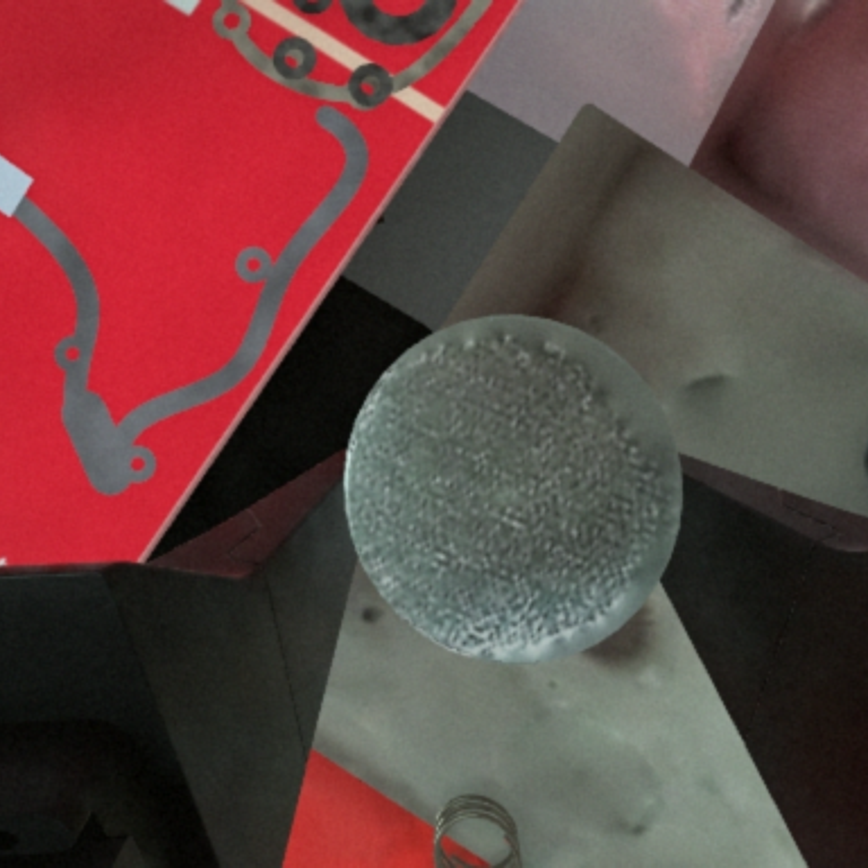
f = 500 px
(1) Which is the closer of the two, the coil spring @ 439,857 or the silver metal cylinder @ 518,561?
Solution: silver metal cylinder
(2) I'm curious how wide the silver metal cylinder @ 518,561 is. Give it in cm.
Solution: 5.5
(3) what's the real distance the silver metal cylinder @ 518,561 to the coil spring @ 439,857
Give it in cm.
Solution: 24.8
